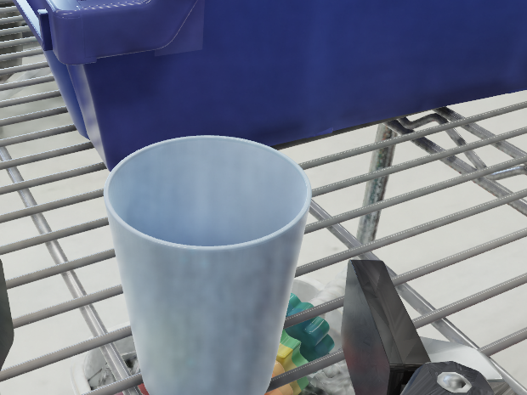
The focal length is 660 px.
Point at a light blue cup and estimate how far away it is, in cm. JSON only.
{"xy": [218, 338], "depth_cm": 15.6}
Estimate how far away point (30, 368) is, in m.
0.199
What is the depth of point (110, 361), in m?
0.205
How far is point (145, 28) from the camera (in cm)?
22.5
